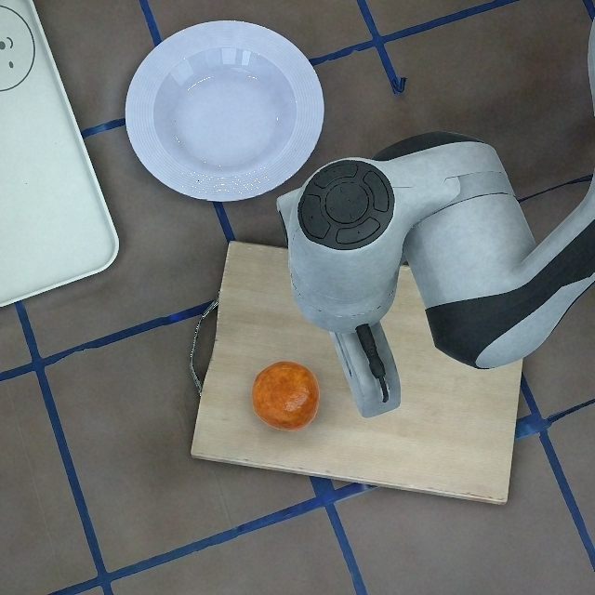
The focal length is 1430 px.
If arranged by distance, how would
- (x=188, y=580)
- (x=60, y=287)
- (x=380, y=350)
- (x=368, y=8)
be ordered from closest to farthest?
(x=380, y=350) < (x=188, y=580) < (x=60, y=287) < (x=368, y=8)

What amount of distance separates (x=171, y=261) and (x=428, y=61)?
0.38 metres

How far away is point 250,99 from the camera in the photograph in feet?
5.33

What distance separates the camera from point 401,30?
5.433ft

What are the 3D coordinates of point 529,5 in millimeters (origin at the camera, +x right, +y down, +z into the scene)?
(269, -339, 1664)

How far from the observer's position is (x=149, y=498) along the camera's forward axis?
1.49 metres

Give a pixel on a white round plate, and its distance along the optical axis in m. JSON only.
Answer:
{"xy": [184, 127], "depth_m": 1.614}

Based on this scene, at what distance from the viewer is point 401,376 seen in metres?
1.51

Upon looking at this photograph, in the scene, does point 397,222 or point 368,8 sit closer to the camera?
point 397,222

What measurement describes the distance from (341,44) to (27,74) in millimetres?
362

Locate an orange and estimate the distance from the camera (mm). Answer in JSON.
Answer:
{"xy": [284, 382], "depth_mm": 1437}

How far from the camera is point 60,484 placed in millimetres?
1493

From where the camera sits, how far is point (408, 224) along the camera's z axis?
3.486ft

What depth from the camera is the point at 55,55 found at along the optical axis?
5.419 ft

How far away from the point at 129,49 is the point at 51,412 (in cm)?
43.4

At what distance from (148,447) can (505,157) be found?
20.07 inches

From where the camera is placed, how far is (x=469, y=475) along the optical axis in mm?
1474

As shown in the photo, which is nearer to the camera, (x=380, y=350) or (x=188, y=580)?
(x=380, y=350)

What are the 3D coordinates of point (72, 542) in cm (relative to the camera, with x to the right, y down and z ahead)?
(-23.2, 25.2, 147.4)
